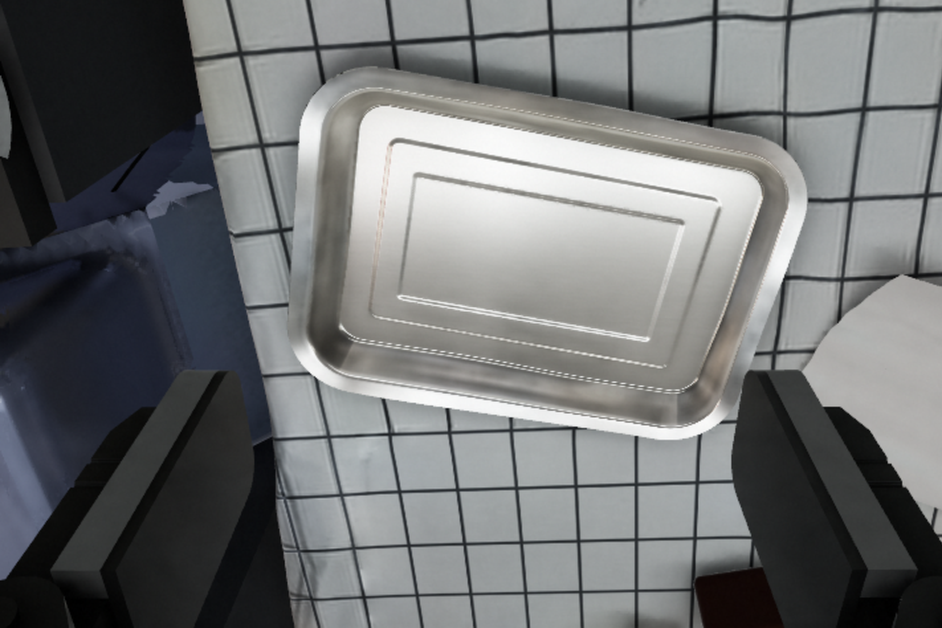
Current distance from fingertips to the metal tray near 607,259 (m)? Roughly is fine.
0.31 m
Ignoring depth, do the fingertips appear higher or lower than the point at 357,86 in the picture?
Lower
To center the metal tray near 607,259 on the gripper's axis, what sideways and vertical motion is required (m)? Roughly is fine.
0.06 m to the right, 0.12 m down
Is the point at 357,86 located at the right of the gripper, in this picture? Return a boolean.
False
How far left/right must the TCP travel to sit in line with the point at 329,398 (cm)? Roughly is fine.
11 cm to the left
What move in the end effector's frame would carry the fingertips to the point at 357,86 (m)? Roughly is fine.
0.07 m to the left, 0.02 m down, 0.27 m forward
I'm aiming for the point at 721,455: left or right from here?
Right
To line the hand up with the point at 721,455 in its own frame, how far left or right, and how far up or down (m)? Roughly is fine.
0.13 m to the right, 0.26 m down
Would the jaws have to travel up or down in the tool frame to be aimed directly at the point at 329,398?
Down
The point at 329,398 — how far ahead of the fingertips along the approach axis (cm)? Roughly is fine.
29 cm
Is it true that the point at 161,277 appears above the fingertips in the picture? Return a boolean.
True
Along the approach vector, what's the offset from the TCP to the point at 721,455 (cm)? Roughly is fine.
28 cm
